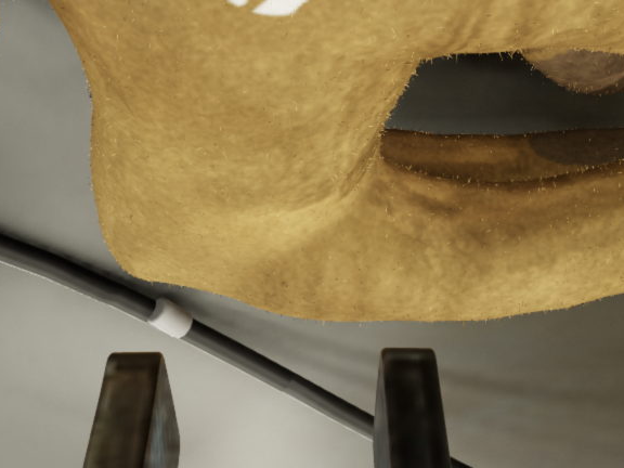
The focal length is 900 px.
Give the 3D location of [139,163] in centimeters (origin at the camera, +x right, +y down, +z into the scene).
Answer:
(-2.7, -1.1, 14.1)

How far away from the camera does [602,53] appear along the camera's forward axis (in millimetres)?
157

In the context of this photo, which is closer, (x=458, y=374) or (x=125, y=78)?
(x=125, y=78)

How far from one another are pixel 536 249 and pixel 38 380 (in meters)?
0.191

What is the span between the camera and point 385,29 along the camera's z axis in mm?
115

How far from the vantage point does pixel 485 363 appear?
0.945 ft

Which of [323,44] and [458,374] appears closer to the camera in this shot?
[323,44]

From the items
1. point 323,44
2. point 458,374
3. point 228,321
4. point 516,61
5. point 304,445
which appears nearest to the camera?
point 323,44

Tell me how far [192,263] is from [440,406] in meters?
0.068

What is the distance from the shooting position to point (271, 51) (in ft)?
0.384

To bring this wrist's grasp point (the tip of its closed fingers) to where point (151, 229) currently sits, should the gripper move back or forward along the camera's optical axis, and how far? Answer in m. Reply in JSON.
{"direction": "forward", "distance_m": 0.035}

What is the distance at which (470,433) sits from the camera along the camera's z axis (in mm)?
323

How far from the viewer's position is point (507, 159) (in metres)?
0.184

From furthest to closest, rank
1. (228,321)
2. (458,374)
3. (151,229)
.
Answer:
(458,374) > (228,321) > (151,229)

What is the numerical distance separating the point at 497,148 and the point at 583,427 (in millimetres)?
171

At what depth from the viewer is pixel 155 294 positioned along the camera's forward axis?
258mm

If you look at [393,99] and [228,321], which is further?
[228,321]

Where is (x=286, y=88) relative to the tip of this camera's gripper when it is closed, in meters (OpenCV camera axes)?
(0.001, -0.042, 0.002)

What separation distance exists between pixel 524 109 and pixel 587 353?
109 millimetres

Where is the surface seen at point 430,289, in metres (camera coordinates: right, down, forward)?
(0.021, 0.010, 0.161)

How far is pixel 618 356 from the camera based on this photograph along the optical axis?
0.940 feet

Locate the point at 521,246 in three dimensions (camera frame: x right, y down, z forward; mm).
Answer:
(37, 2, 158)

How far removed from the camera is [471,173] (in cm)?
18.4

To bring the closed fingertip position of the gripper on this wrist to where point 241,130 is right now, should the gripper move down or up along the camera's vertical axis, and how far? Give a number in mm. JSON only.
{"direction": "up", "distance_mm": 37}

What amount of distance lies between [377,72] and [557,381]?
199 mm

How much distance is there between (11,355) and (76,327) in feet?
0.090

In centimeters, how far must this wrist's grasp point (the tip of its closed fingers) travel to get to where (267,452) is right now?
22.0
